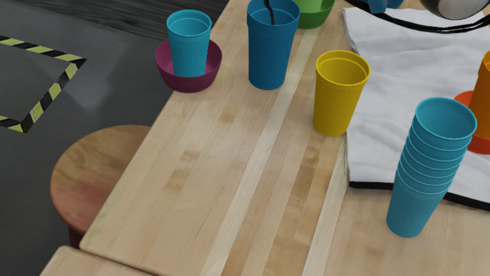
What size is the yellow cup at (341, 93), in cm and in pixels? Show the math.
True size ≈ 14.1 cm
Edge pixels: (339, 135), (344, 50)
Apparent size = √((344 - 339)² + (135 - 50)²) = 85 px
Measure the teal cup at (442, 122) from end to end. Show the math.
True size ≈ 7.2 cm
Edge pixels: (415, 113), (474, 133)
Apparent size = √((474 - 415)² + (133 - 113)²) = 62 px
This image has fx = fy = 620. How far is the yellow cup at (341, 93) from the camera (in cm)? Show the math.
Distance from the camera = focal length × true size / apparent size = 620 × 14.1 / 85 = 102.8 cm
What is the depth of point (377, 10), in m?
0.910
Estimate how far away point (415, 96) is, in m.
1.127
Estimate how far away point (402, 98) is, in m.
1.119
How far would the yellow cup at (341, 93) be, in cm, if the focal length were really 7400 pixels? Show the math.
Distance from the camera = focal length × true size / apparent size = 7400 × 14.1 / 85 = 1227.5 cm
